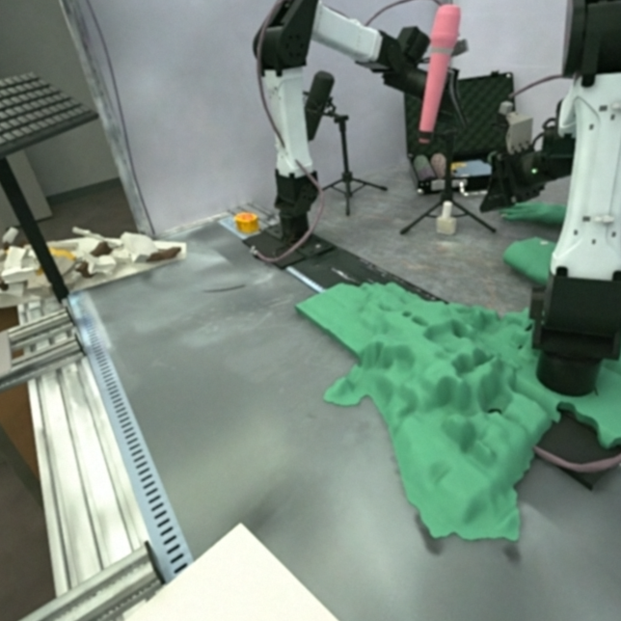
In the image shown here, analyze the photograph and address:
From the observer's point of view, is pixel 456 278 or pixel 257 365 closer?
pixel 257 365

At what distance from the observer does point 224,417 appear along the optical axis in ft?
1.923

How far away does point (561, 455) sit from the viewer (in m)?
0.474

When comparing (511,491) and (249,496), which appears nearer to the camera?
(511,491)

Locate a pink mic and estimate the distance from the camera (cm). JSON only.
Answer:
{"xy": [439, 69], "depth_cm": 79.4}

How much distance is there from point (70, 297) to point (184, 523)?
611 mm

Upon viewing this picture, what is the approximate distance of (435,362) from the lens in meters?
0.537

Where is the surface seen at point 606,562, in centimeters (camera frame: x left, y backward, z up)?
(-25.0, -39.6, -21.3)

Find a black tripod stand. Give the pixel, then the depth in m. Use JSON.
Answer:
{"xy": [449, 134], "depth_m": 0.861}

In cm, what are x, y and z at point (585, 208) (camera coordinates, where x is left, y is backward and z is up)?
(-27.5, -45.2, 10.2)

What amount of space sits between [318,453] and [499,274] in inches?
18.70

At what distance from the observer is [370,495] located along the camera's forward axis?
1.551 ft

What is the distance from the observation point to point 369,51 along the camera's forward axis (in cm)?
88.0

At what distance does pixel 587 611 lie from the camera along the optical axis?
0.369m

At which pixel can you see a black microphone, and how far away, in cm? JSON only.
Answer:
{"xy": [321, 86], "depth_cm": 102.3}

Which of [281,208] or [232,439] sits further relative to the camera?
[281,208]

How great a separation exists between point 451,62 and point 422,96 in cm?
56.0

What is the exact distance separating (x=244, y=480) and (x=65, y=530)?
0.197 meters

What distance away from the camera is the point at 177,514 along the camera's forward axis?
0.480 m

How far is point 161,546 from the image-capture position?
1.496ft
